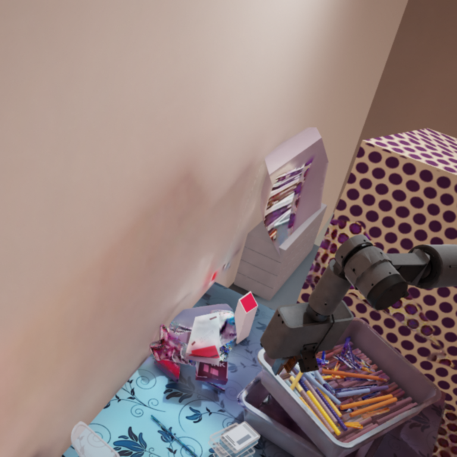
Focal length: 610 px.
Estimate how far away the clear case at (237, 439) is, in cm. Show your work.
Real size ~ 6.9 cm
Endpoints: (223, 449), (254, 429)
Size in pixels = sqrt((254 - 223)**2 + (449 - 429)**2) = 37 px
Distance = focal length * real size / size in pixels = 610 * 6.9 / 37 = 113.8 cm
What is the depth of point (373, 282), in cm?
85.5
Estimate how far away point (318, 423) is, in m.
1.072
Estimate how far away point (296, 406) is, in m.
1.133
